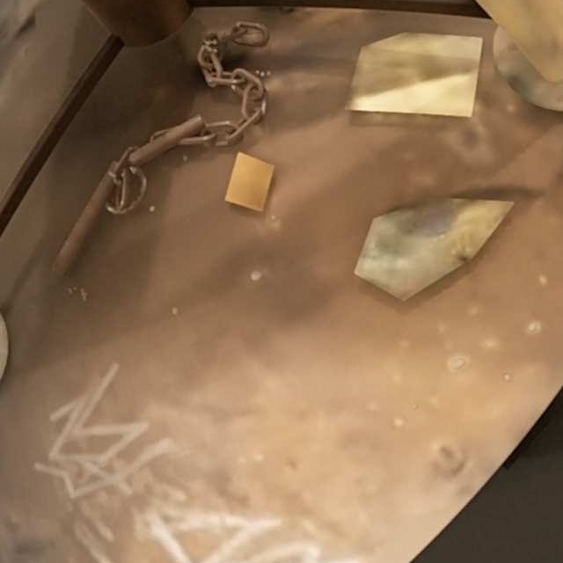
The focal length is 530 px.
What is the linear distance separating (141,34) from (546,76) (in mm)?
132

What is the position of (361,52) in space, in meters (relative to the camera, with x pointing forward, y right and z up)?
(0.158, 0.027, 0.073)

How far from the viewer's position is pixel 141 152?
16.5 centimetres

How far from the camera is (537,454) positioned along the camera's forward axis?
1.672 ft

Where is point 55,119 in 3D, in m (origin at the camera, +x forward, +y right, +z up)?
(0.162, -0.076, 0.053)

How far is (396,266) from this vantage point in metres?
0.137

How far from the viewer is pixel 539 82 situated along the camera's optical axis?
5.47 inches

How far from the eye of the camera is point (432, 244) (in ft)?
0.450

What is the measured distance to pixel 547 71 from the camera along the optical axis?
5.09 inches

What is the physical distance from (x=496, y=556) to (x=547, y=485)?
0.093m

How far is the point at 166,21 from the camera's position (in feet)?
0.527

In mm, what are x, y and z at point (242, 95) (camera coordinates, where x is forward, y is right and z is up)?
(168, -13, 61)

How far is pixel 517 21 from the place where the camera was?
11.3 cm

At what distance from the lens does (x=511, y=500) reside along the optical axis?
506 mm
